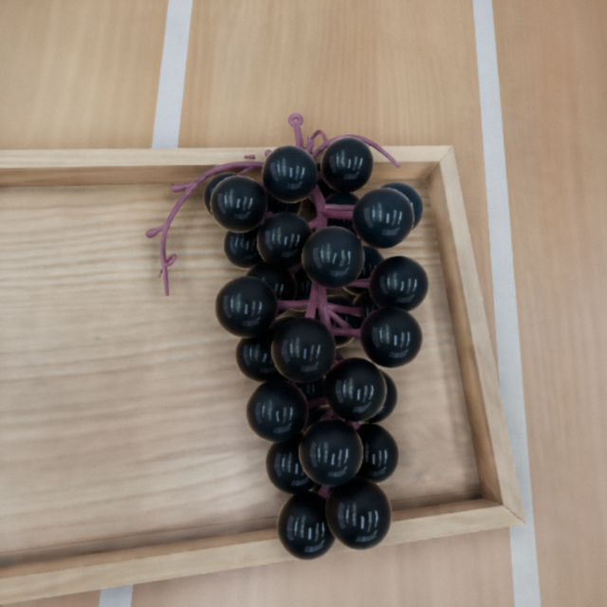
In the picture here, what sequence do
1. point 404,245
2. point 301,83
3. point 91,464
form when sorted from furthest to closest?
point 301,83 → point 404,245 → point 91,464

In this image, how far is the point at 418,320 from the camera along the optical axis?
20.5 cm

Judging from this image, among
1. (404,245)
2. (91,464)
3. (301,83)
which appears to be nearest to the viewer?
(91,464)

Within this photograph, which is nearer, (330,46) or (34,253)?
(34,253)

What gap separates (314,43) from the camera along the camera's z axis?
9.58 inches

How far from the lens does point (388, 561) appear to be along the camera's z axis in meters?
0.191

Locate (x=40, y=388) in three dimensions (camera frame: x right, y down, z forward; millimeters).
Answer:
(-99, 32, 178)

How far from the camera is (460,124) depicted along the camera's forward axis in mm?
244

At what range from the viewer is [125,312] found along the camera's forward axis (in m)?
0.189

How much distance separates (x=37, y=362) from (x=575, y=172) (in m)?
0.269

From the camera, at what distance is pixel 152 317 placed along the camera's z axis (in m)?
0.190

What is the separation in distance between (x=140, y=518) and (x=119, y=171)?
0.438ft

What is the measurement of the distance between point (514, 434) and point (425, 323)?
0.065 meters

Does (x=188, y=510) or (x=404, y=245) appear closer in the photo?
(x=188, y=510)

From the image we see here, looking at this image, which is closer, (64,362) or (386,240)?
(386,240)

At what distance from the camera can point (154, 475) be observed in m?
0.176

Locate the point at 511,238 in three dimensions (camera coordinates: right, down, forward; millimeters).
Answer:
(103, -32, 233)

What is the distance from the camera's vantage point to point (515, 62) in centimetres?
25.9

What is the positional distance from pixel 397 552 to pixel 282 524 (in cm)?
6.6

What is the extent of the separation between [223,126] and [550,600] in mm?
253

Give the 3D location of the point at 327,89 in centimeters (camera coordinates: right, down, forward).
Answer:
(1.2, -10.8, 23.8)

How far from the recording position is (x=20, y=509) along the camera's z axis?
0.551 ft

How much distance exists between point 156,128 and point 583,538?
10.38 inches
